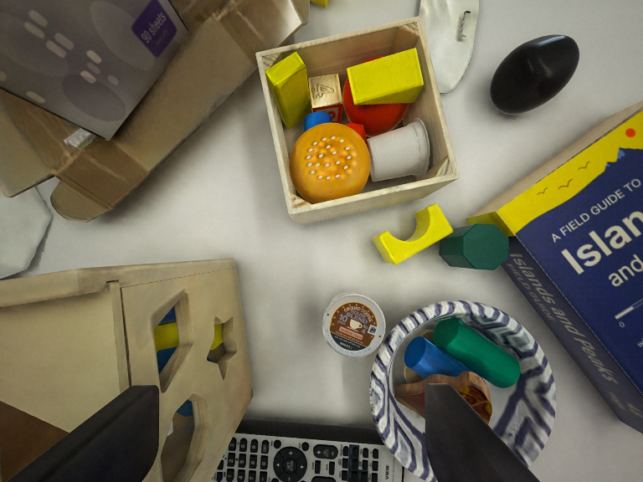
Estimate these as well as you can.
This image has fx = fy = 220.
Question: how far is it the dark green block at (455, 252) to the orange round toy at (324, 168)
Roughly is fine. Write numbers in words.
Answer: Thirteen centimetres.

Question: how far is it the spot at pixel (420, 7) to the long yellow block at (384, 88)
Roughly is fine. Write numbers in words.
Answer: Fifteen centimetres.

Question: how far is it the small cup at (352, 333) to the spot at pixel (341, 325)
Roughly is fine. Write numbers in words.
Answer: One centimetre.

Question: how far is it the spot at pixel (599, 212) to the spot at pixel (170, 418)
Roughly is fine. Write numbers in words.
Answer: Thirty-three centimetres.

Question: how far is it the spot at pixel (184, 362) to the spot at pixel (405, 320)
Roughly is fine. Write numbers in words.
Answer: Sixteen centimetres.

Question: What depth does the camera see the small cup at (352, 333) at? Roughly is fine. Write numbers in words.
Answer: Seventeen centimetres.

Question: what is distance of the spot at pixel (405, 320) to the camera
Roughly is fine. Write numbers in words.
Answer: Eighteen centimetres.

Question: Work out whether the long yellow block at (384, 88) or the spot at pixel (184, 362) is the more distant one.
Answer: The long yellow block at (384, 88).

